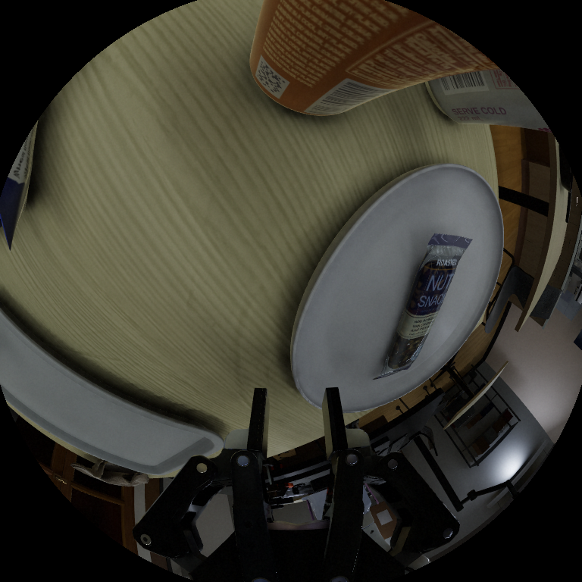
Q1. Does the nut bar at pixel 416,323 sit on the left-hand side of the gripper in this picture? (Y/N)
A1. N

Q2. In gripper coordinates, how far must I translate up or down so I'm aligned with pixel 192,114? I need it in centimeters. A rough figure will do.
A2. up by 15 cm

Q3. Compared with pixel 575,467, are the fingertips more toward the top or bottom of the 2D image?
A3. top

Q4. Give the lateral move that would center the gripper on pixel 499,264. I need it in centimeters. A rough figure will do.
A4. right by 24 cm

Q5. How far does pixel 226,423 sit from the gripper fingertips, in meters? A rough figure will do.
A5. 0.13 m

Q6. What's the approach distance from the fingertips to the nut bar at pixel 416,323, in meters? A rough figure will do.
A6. 0.05 m

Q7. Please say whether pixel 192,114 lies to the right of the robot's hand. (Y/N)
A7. N

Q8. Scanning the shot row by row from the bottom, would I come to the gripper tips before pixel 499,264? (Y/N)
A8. Y

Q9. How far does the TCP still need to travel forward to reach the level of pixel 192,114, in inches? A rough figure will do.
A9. 1 in

